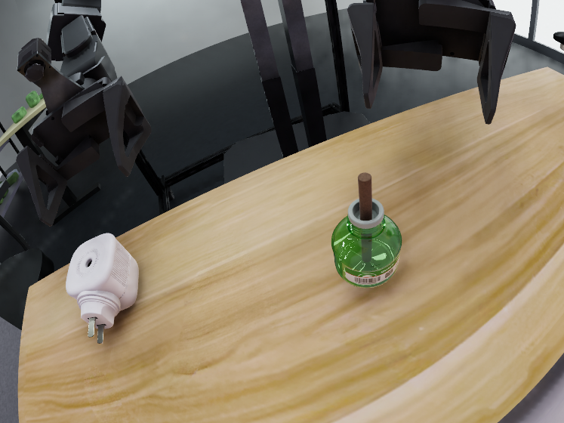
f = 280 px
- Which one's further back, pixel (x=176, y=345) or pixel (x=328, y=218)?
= pixel (x=328, y=218)
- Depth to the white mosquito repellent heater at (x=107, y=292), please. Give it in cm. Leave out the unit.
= 19.3
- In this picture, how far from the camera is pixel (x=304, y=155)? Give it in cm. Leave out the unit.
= 29.7
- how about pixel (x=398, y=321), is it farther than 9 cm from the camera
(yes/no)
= yes
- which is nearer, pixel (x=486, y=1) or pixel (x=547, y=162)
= pixel (x=486, y=1)
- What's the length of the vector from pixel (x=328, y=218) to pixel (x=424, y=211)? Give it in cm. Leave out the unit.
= 8.1
